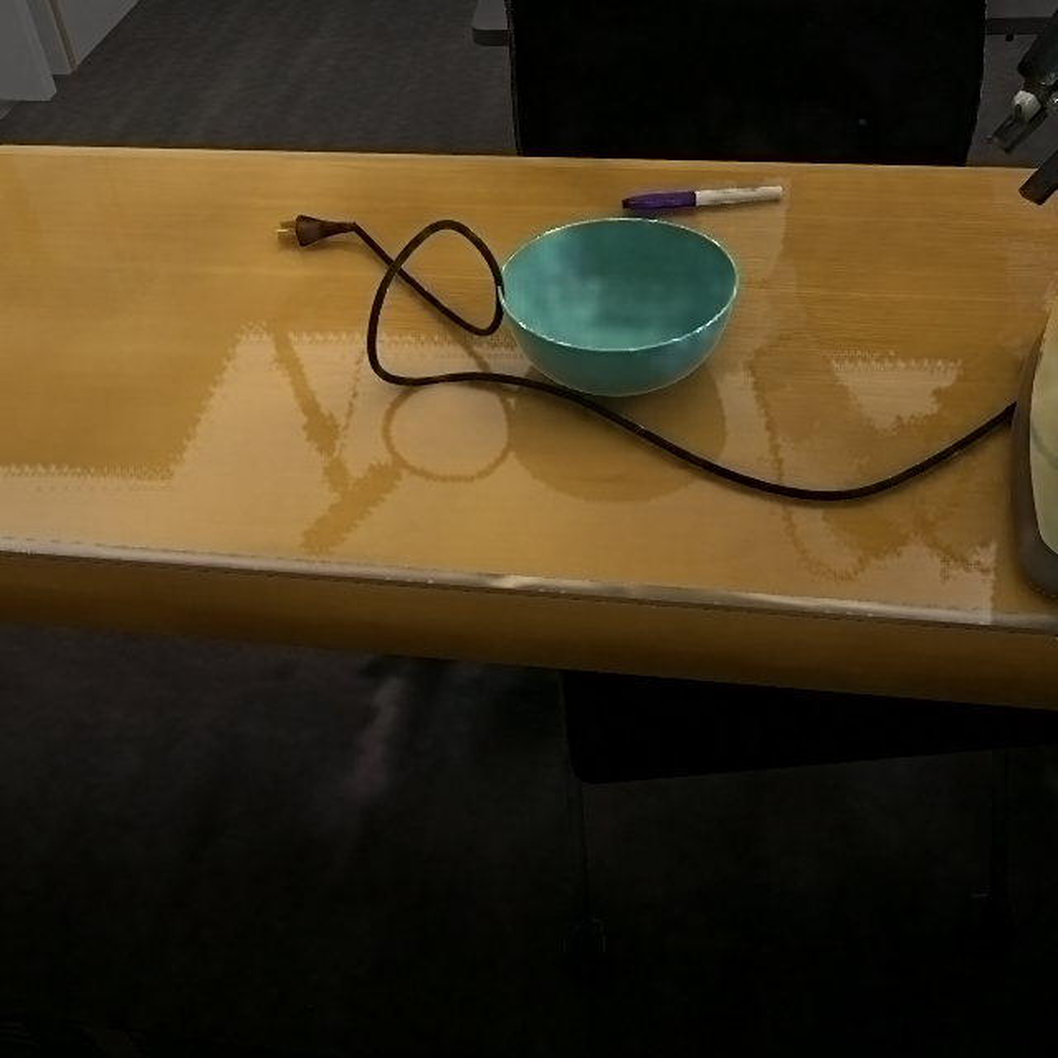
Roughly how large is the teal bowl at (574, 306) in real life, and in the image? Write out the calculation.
Real size ~ 16.8 cm
Edges: (502, 307), (732, 307)
Apparent size = 732 - 502 = 230 px
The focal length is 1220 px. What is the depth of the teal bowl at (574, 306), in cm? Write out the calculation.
Distance = focal length * real size / apparent size = 1220 * 16.8 / 230 = 89.1 cm
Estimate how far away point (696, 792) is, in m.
1.570
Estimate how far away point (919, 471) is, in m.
0.797
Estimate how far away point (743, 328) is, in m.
0.928
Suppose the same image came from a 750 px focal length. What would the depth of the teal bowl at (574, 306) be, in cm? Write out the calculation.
Distance = focal length * real size / apparent size = 750 * 16.8 / 230 = 54.8 cm
